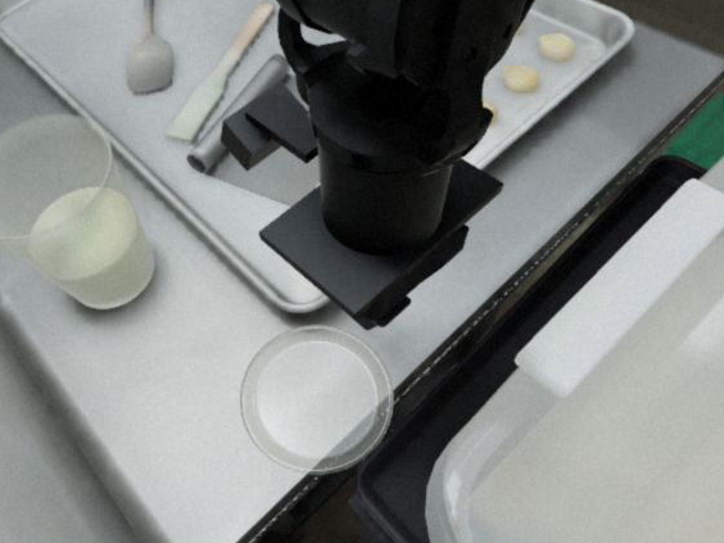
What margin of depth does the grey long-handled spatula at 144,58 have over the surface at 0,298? 152 mm
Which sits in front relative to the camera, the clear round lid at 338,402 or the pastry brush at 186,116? the clear round lid
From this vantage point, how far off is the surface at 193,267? 475 mm
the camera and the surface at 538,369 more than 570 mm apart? no
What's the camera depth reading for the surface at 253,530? 370 mm
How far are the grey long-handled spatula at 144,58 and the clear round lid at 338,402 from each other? 463 mm
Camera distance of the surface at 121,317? 448 mm
